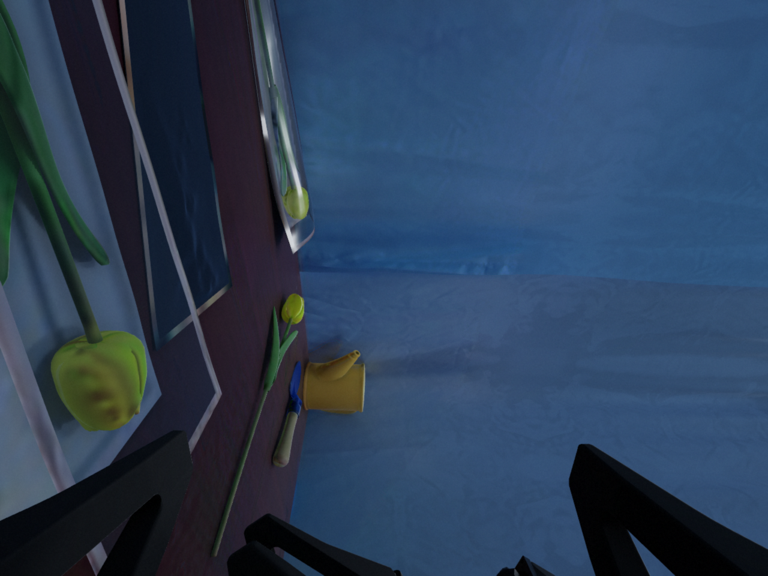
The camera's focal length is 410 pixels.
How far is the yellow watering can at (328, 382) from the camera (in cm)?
80.0
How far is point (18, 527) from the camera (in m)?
0.063
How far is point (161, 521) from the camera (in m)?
0.094
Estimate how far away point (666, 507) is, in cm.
7.5
